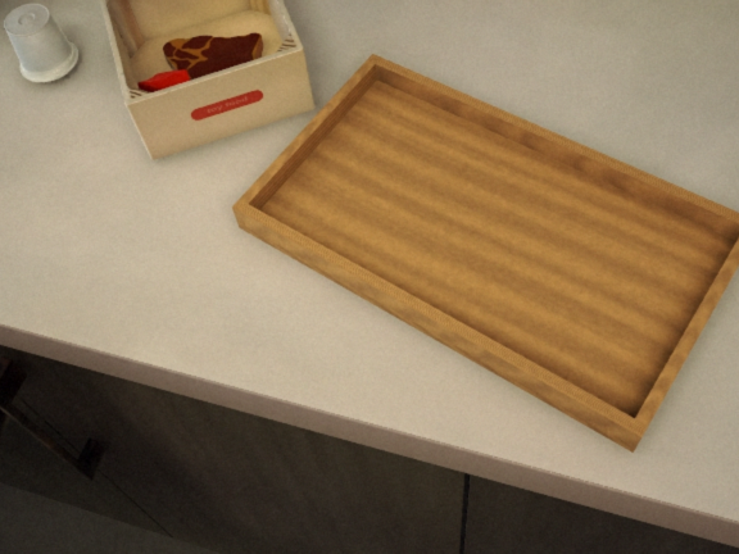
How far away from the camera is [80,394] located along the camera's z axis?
0.706 metres

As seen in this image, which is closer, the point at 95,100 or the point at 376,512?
the point at 95,100

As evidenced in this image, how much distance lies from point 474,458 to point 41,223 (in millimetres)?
355

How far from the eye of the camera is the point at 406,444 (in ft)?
1.687

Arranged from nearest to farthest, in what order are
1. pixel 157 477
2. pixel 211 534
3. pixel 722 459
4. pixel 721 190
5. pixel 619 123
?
pixel 722 459
pixel 721 190
pixel 619 123
pixel 157 477
pixel 211 534

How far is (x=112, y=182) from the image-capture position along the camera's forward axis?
2.035 ft

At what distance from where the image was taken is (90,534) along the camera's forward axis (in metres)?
1.353

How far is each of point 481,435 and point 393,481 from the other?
16.6 centimetres

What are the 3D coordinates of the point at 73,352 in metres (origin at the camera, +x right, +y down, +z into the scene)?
(-0.202, 0.051, 0.561)

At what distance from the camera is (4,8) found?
0.736 meters

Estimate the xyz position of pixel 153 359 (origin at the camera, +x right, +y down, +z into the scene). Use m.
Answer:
(-0.141, 0.054, 0.539)

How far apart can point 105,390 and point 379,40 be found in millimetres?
362

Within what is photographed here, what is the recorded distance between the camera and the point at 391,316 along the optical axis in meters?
0.543

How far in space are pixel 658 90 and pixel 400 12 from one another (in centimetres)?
21.7

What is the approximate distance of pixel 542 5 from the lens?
2.239ft

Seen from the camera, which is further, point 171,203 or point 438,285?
point 171,203

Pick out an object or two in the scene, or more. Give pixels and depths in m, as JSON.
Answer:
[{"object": "wooden tray", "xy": [456, 332], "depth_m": 0.505}, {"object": "white coffee capsule", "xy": [54, 50], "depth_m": 0.662}]

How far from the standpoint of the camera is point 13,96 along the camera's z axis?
26.64 inches
